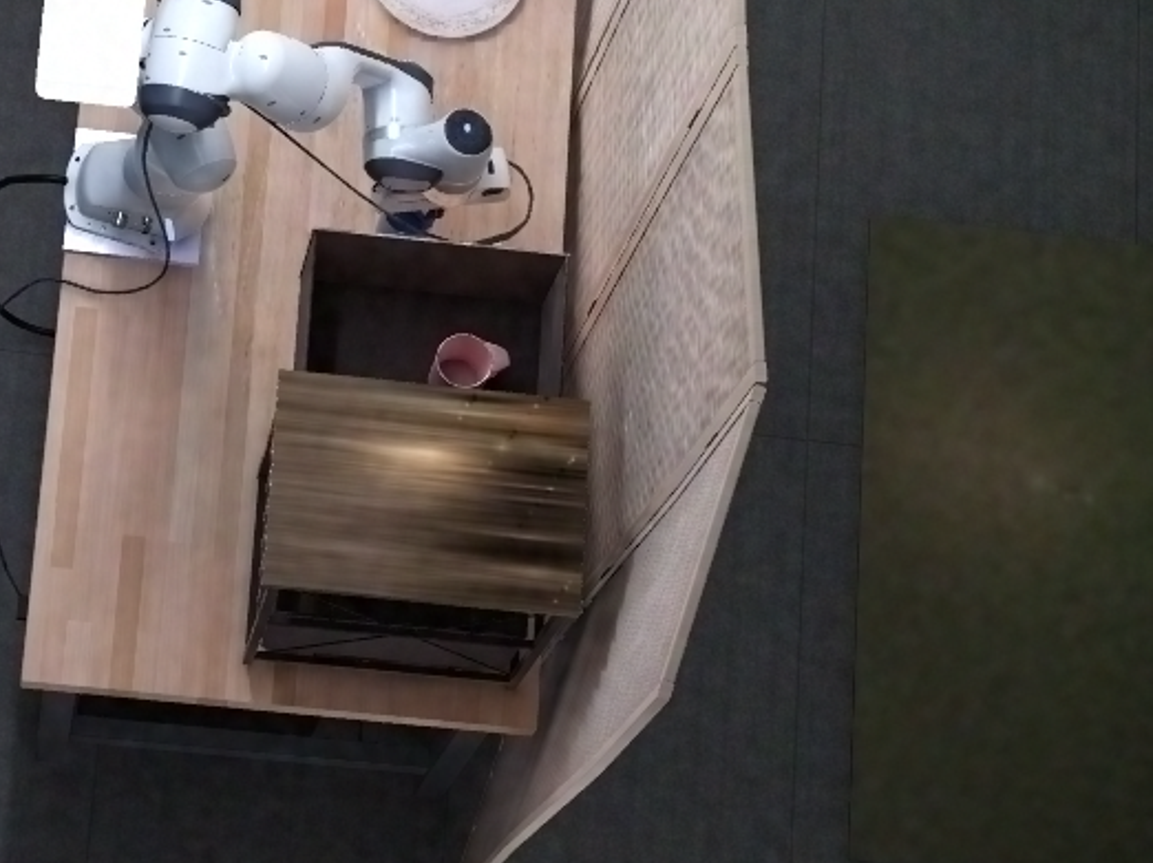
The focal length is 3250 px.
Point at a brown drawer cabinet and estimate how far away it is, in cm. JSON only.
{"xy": [352, 488], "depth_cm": 437.3}
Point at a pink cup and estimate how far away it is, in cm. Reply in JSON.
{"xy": [473, 358], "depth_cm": 464.1}
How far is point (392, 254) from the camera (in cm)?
456.9
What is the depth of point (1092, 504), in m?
5.815
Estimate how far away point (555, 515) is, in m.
4.391
